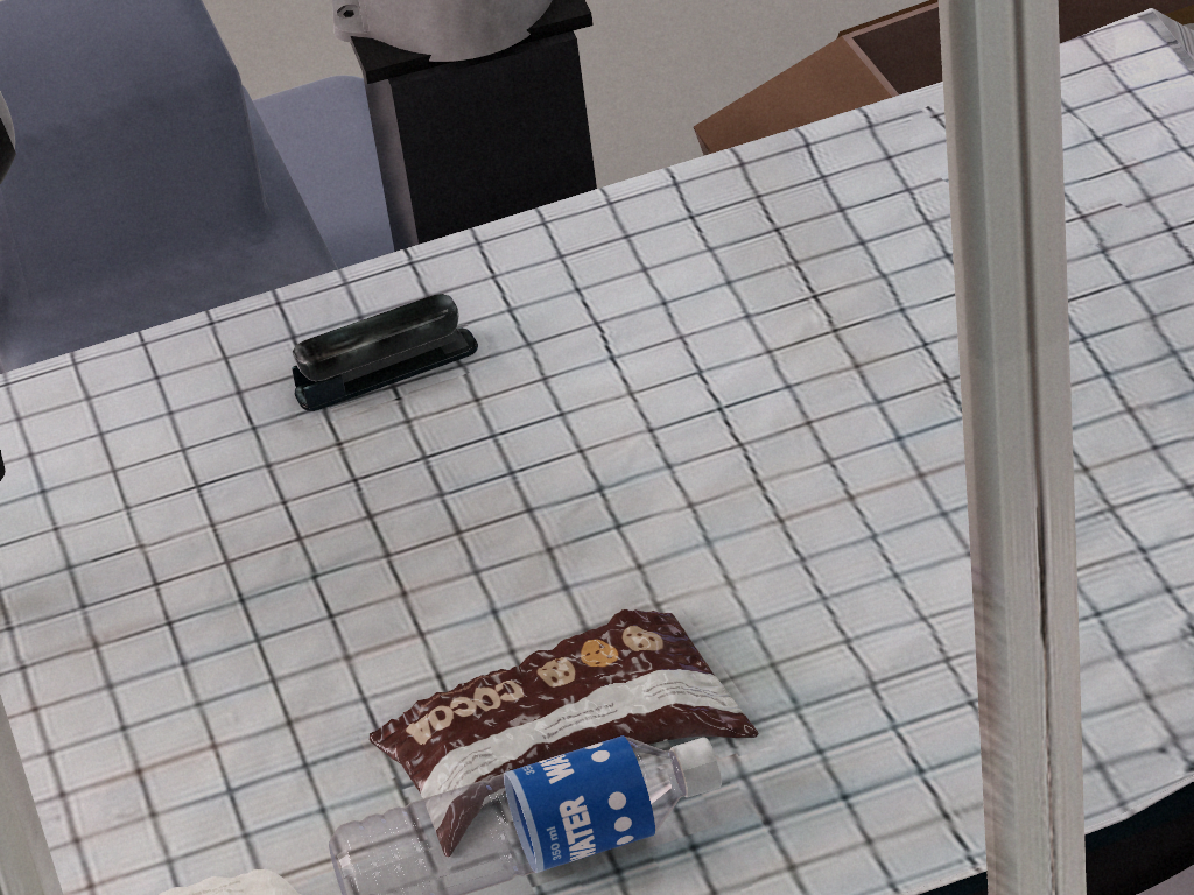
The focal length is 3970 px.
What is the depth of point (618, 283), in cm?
266.2
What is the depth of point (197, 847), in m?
2.33
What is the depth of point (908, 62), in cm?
323.0
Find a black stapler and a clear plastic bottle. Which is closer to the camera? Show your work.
Black stapler: at (414, 343), depth: about 259.6 cm
Clear plastic bottle: at (465, 844), depth: about 224.2 cm
Compare the depths: 224.2 < 259.6
Closer to the camera: clear plastic bottle
